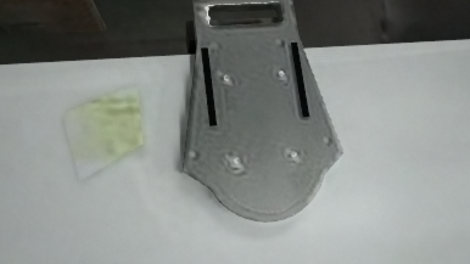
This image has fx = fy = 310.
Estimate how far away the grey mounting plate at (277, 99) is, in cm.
37.6
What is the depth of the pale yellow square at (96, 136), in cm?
33.8
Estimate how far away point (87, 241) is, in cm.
33.9
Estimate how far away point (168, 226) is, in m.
0.352
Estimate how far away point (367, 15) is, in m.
1.141
